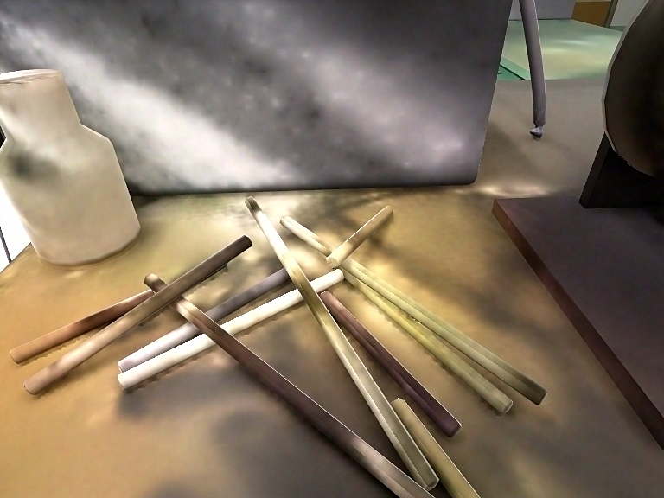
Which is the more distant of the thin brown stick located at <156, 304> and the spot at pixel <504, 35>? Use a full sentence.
Checking the thin brown stick located at <156, 304> against the spot at pixel <504, 35>, the farther from the camera turns out to be the spot at pixel <504, 35>.
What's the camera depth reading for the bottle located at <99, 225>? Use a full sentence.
In this image, the depth of the bottle located at <99, 225> is roughly 11.2cm.
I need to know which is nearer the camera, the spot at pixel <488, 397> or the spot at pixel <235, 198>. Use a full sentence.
In this photo, of the spot at pixel <488, 397> and the spot at pixel <235, 198>, the one closer to the camera is the spot at pixel <488, 397>.
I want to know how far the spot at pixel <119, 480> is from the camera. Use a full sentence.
The photo places the spot at pixel <119, 480> at a depth of 6.8cm.
